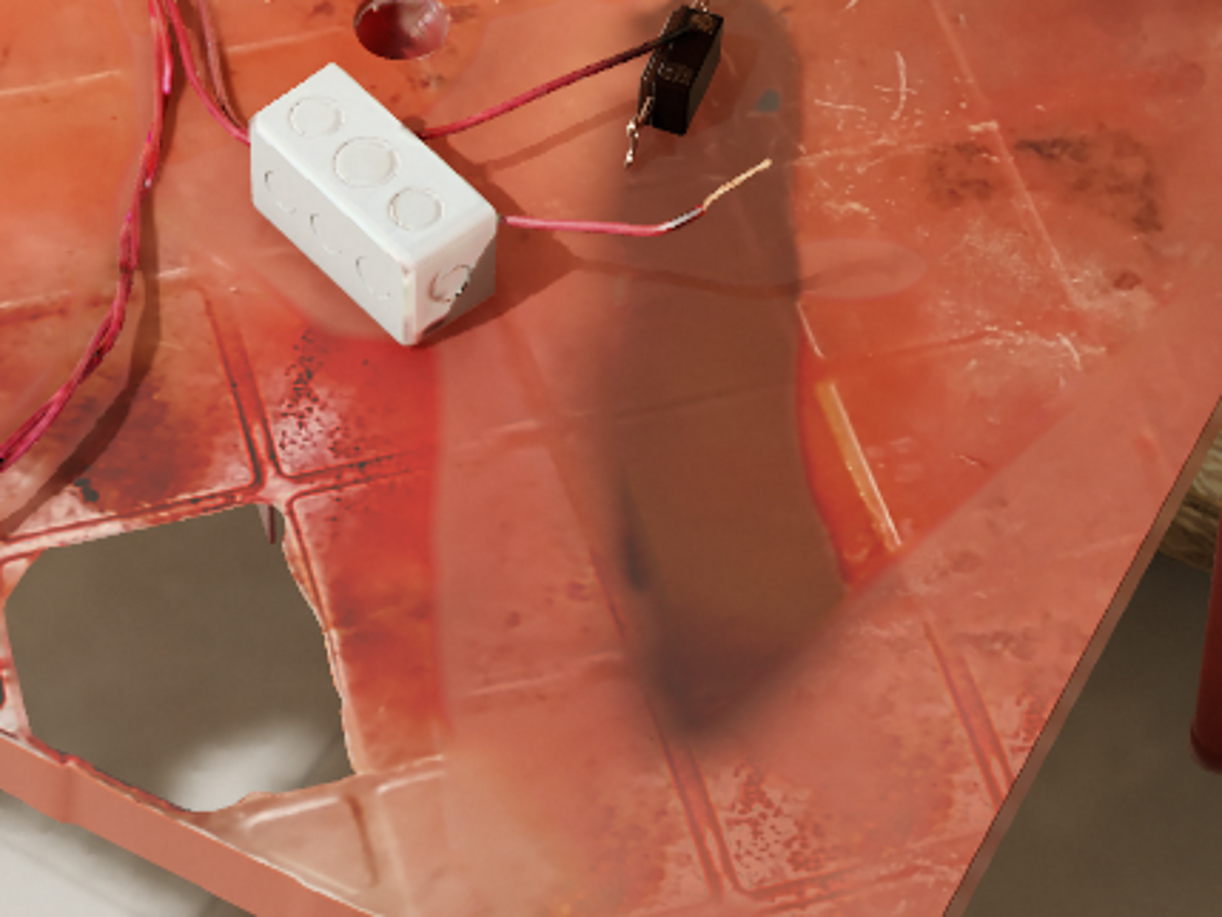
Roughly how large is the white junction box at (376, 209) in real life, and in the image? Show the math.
Physical size ≈ 12.0 cm
Edge pixels: (267, 107), (477, 304)
Apparent size = √((477 − 267)² + (304 − 107)²) = 288 px
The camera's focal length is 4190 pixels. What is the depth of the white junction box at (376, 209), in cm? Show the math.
Depth = focal length × physical size / apparent size = 4190 × 12.0 / 288 = 174.6 cm
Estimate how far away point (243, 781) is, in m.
2.468
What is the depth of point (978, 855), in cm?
162.5
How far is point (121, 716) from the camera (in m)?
2.491
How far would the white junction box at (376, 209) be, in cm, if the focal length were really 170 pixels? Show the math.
Depth = focal length × physical size / apparent size = 170 × 12.0 / 288 = 7.1 cm
